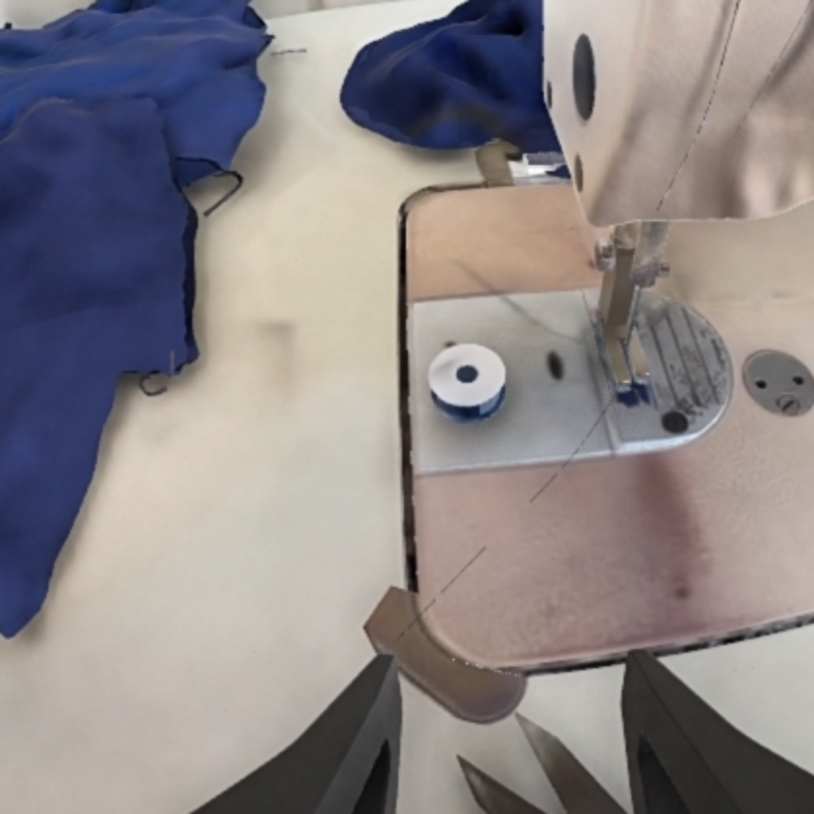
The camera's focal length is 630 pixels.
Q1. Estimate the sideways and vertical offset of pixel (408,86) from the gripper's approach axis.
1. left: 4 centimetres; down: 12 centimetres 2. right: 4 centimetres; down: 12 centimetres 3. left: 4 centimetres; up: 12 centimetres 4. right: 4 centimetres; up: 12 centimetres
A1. 3

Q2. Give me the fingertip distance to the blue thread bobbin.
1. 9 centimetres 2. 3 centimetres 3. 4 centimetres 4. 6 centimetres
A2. 1

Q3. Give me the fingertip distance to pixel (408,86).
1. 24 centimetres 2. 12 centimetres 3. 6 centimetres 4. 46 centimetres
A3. 1

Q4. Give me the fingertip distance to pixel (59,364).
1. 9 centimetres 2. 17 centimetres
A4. 2

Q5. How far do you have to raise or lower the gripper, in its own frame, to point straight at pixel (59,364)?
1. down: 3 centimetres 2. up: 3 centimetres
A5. 2

